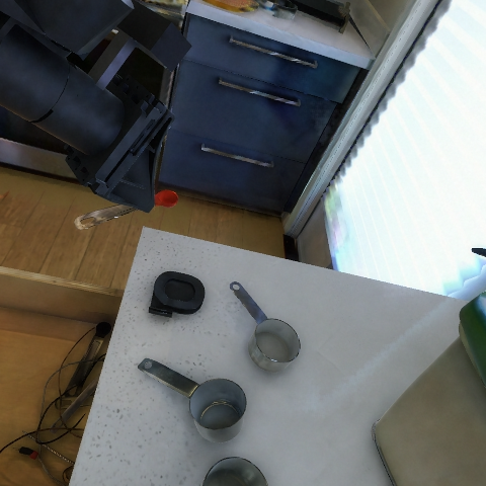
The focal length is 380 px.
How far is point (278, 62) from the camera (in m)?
1.440
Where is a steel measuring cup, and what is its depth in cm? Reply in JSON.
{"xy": [208, 405], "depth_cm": 39.9}
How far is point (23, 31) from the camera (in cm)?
25.6
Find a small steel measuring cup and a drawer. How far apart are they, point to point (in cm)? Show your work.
Small steel measuring cup: pixel (276, 339), depth ≈ 47.8 cm
Drawer: pixel (251, 51), depth ≈ 141.4 cm
Difference in the image plane ≈ 82.6 cm
Depth difference = 141.4 - 47.8 = 93.6 cm
Distance = √(difference in the image plane² + depth difference²) = √(82.6² + 93.6²) = 124.8 cm
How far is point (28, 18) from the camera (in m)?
0.233
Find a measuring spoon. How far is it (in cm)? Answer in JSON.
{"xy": [105, 215], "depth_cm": 40.5}
